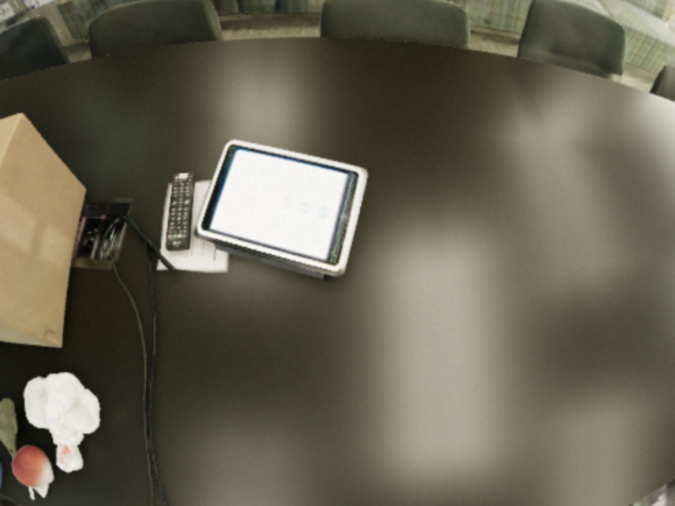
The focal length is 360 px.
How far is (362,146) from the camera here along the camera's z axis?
2.427ft

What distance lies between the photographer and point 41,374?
0.511 metres

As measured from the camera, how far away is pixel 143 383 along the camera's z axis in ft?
1.751

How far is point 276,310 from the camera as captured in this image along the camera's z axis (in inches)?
23.68

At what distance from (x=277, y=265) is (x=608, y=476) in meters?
0.799

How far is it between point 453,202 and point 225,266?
0.455m

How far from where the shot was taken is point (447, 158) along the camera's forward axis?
74.2cm

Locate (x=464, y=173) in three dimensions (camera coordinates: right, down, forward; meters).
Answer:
(0.272, -0.163, 0.729)

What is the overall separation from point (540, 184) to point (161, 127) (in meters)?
0.885

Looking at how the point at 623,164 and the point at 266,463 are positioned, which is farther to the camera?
the point at 623,164

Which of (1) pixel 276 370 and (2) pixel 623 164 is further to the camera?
(2) pixel 623 164

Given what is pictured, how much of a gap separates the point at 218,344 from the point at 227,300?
3.05 inches

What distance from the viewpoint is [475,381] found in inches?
22.53

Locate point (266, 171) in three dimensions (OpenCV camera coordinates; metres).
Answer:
(-0.126, -0.146, 0.630)

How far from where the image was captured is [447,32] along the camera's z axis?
0.912 meters

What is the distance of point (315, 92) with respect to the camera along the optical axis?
796mm

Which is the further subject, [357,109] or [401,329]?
[357,109]
